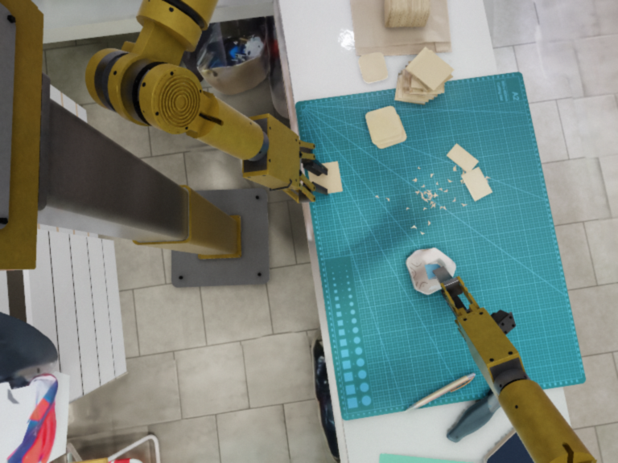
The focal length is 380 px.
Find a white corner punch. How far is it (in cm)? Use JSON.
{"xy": [420, 272], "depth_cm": 68.8}
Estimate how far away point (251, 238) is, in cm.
175.9
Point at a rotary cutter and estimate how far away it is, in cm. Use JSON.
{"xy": [471, 424], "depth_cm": 67.2}
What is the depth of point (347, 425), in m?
0.686
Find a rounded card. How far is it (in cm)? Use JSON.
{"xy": [372, 63], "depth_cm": 75.1}
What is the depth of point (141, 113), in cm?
36.8
